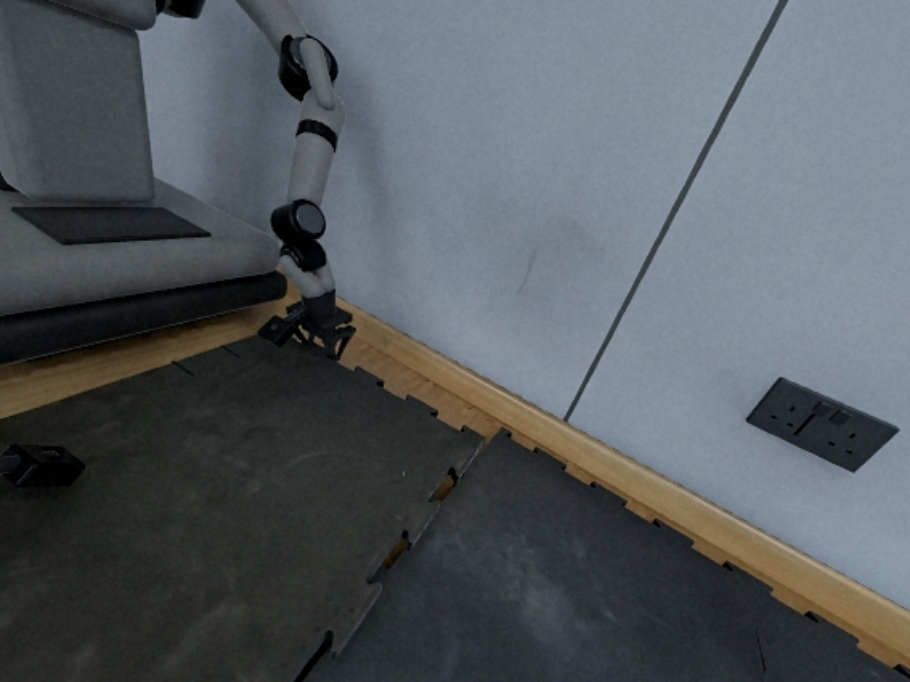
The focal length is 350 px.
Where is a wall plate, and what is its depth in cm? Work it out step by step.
Location: (840, 437)
Opposite edges: (810, 452), (834, 399)
Size in pixels = sqrt((834 - 810)^2 + (452 - 399)^2) = 58 px
Physical size: about 9.0 cm
Depth = focal length * physical size / size in pixels = 350 * 9.0 / 58 = 54.3 cm
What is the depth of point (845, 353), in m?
0.492
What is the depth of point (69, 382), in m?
0.544
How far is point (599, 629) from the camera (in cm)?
44.2
